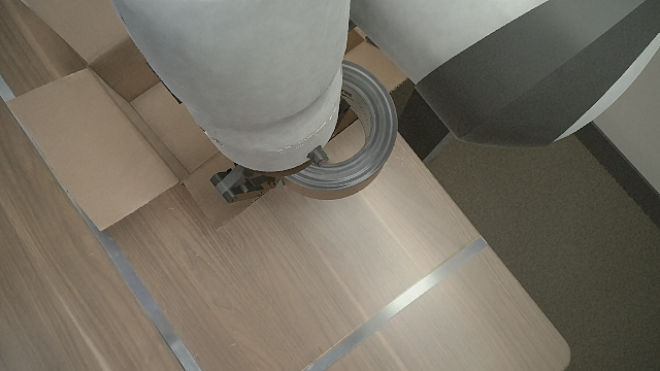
**Checking: how far is the spot at (304, 345) from my camera right now?**
I'd estimate 63.2 cm.

**Find the distance between the spot at (45, 123) and the camera.**
Close to 52.8 cm.

**the spot at (360, 295) or the spot at (648, 184) nearer to camera**
Closer: the spot at (360, 295)

**Say whether the spot at (449, 88) sits closer to the lens than the spot at (405, 117) does.**
yes

**I'd like the distance from the camera to the spot at (22, 287).**
The camera is 63.8 cm from the spot at (22, 287).

